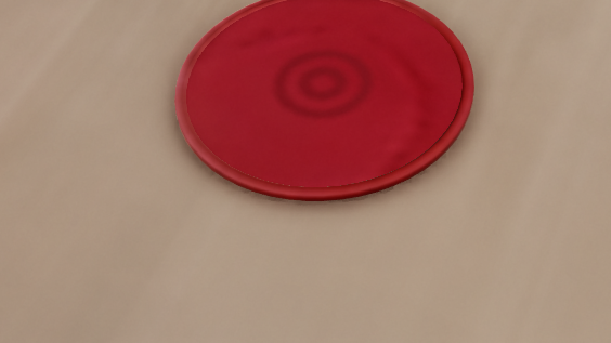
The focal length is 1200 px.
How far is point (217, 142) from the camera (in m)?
0.35
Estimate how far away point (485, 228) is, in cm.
32.2
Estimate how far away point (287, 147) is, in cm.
34.6
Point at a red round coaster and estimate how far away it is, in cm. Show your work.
Location: (358, 71)
Endpoints: (175, 94), (474, 94)
Size in pixels = 474 - 175 = 299 px
True size: about 9.0 cm
Depth = focal length * true size / size in pixels = 1200 * 9.0 / 299 = 36.1 cm
